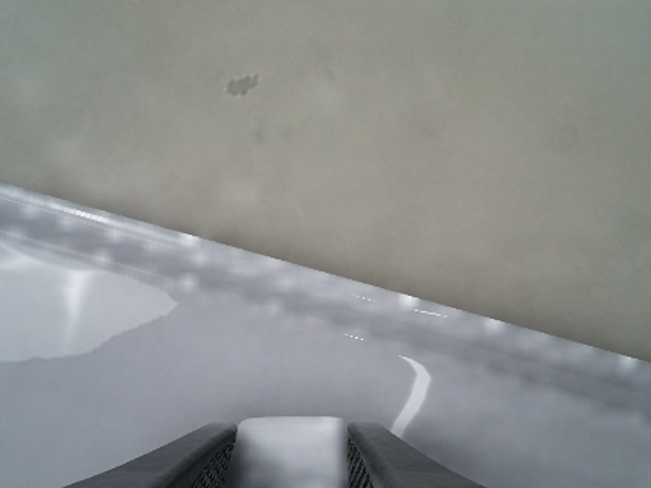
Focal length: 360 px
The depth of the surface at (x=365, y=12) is 15.4cm.
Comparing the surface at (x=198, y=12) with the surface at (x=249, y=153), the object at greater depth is the surface at (x=198, y=12).
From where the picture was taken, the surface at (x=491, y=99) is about 14.0cm away.
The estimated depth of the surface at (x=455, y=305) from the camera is 11.4cm.
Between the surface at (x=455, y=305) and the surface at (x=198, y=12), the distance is 15.7cm.
